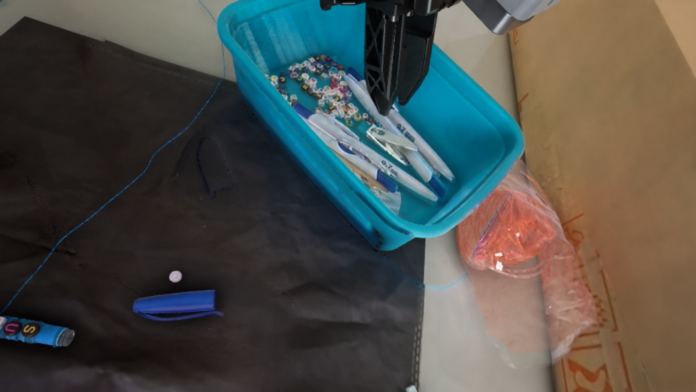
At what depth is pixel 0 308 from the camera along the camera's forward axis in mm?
187

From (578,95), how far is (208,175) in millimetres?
318

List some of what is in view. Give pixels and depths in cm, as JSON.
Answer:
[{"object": "blue pen cap", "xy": [183, 299], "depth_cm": 20.1}, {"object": "metal nail clipper", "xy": [383, 137], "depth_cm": 29.2}, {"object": "white pen", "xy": [438, 185], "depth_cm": 29.1}]

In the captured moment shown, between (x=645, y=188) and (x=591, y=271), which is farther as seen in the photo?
(x=591, y=271)

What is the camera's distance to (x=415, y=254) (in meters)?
0.272

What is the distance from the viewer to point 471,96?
0.913 feet

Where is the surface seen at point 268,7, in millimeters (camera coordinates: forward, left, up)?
(262, 59, 139)

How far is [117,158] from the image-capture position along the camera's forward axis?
0.797ft

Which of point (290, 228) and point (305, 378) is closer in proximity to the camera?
point (305, 378)

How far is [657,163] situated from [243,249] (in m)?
0.274

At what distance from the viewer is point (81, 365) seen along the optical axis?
18.5cm

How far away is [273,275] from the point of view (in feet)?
0.769

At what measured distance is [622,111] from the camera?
0.862 ft

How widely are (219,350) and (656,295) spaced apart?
0.834 feet

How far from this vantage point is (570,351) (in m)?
0.248

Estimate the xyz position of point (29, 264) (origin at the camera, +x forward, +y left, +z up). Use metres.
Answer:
(0.200, 0.180, -0.039)

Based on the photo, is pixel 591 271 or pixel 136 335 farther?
pixel 591 271

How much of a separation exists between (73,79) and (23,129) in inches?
2.02
